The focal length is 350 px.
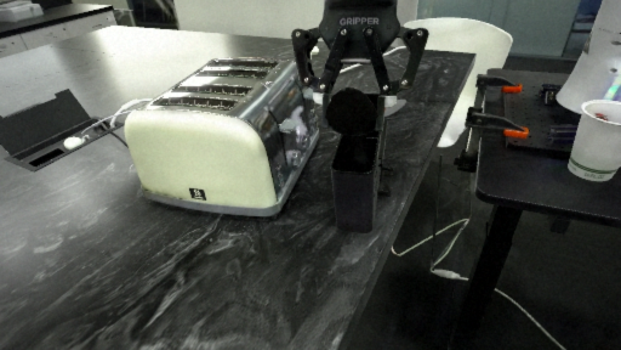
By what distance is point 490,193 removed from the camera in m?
0.565

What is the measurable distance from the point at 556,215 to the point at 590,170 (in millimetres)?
105

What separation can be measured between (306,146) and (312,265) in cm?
23.8

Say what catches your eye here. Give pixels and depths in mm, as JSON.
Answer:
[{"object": "black outlet cover lid", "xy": [72, 112], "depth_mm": 896}, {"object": "black spoon", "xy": [353, 112], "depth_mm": 360}, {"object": "white paper cup", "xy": [592, 142], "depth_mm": 542}]

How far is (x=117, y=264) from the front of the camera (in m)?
0.512

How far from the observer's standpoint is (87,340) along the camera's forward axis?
1.370ft

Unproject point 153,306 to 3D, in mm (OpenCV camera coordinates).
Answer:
(-200, 168, 450)

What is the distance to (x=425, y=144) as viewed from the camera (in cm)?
72.2

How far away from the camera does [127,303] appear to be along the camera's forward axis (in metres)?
0.457

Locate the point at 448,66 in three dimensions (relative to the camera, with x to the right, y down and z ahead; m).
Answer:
(0.418, -0.330, 1.072)

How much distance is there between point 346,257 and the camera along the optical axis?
0.495m

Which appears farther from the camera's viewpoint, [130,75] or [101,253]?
[130,75]

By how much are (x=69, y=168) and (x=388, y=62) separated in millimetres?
919

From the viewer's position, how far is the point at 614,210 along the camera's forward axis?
0.516 m

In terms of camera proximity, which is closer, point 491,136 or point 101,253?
point 101,253

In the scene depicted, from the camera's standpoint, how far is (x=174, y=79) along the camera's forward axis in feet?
3.722

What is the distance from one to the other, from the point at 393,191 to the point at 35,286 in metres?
0.551

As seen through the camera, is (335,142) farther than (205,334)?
Yes
